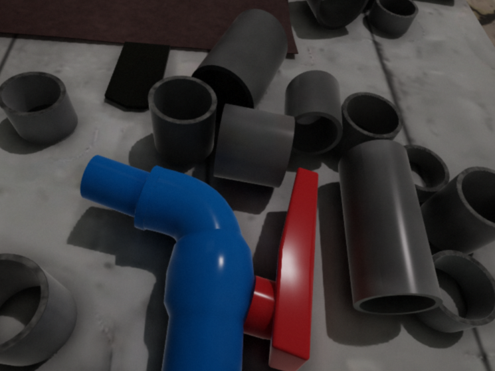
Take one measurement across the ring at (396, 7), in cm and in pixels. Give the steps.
Real size ≈ 2.5 cm
Edges: (372, 4), (412, 22)
Size in the image = sqrt((412 - 372)^2 + (22 - 4)^2) = 44 px
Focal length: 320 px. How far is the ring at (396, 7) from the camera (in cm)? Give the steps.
Distance from the camera = focal length * real size / size in the image = 320 * 2.5 / 44 = 18.2 cm
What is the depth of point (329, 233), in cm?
12.2
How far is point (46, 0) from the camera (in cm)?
16.2
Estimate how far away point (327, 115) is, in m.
0.119
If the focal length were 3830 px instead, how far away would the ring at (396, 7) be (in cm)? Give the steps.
Distance from the camera = focal length * real size / size in the image = 3830 * 2.5 / 44 = 217.6 cm
